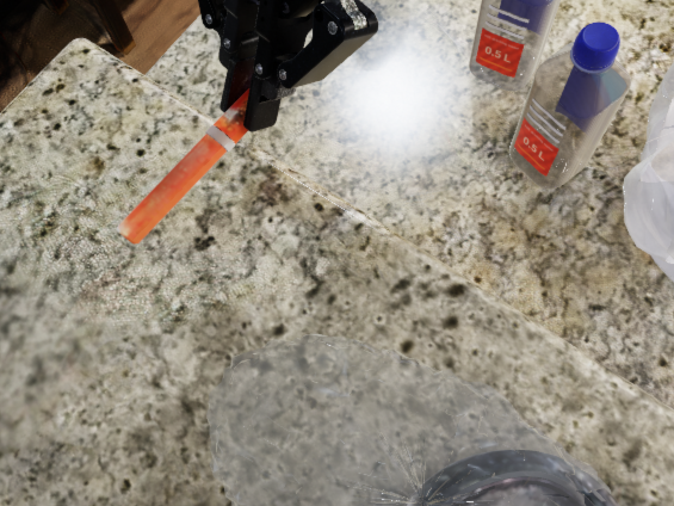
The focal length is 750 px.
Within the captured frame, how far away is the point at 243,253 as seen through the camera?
566mm

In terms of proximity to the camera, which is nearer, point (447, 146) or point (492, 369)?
point (492, 369)

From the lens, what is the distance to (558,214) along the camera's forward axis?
0.690m

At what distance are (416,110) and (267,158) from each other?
0.205 metres

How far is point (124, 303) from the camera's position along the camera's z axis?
1.822ft

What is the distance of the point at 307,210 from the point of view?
1.890 feet

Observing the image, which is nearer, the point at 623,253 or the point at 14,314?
the point at 14,314

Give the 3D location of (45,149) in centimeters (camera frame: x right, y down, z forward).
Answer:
(-24.1, -8.5, 60.8)

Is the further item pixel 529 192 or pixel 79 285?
pixel 529 192

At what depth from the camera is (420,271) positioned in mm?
554

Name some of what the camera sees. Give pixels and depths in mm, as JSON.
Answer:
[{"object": "orange marker", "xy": [149, 207], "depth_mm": 440}]

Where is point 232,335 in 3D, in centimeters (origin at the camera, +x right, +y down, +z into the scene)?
(-7.6, 6.0, 54.3)

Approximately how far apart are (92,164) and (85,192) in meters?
0.026

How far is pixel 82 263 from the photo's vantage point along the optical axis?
22.40 inches

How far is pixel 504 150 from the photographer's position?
716 millimetres

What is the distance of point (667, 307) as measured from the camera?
65.5 centimetres

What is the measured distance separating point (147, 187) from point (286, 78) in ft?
0.760

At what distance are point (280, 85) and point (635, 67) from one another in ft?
1.535
